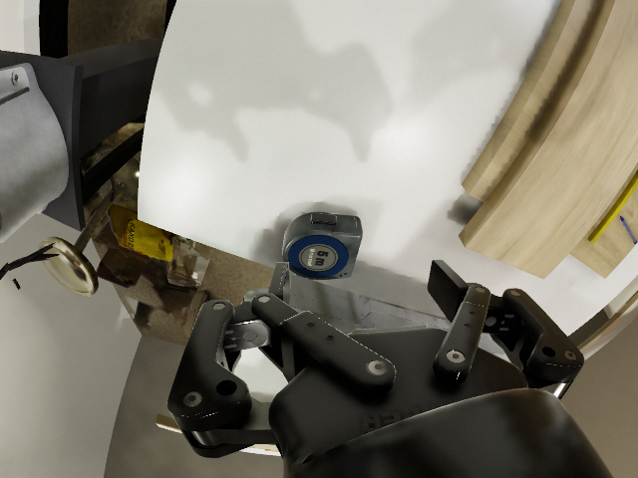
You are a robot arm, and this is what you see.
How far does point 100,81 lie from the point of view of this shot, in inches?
9.1 inches
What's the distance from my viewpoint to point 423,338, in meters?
0.089 meters
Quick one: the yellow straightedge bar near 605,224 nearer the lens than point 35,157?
nope
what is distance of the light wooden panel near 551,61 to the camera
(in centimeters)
12.7 centimeters
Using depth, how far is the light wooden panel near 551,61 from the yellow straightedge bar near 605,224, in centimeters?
25.2 centimeters
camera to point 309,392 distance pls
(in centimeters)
6.8 centimeters
